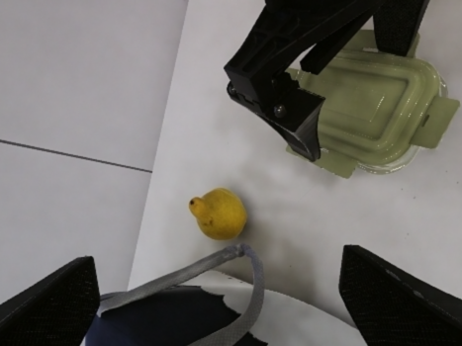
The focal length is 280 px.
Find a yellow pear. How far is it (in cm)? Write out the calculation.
Pixel: (219, 212)
Edge pixels: (208, 192), (232, 239)
Size in pixels = sqrt((232 - 208)^2 + (239 - 192)^2) = 53 px
True size: about 7.1 cm
Depth = focal length * true size / size in pixels = 280 * 7.1 / 53 = 37.5 cm
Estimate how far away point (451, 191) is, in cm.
25.7
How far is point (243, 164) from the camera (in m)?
0.43
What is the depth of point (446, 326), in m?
0.06
